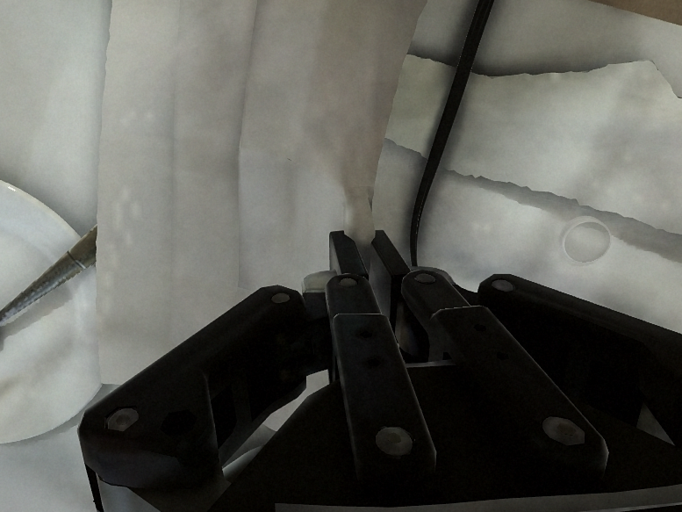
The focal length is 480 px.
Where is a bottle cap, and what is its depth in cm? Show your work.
Position in the image: (586, 236)
Edge pixels: (585, 216), (585, 263)
Size in the image = 263 − 216 = 47 px
Real size ≈ 2.6 cm
Distance from the camera = focal length × real size / size in the image = 480 × 2.6 / 47 = 26.6 cm
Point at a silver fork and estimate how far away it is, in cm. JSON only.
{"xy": [78, 257], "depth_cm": 24.8}
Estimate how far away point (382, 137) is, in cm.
16.8
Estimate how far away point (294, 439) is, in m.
0.080
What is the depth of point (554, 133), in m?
0.237
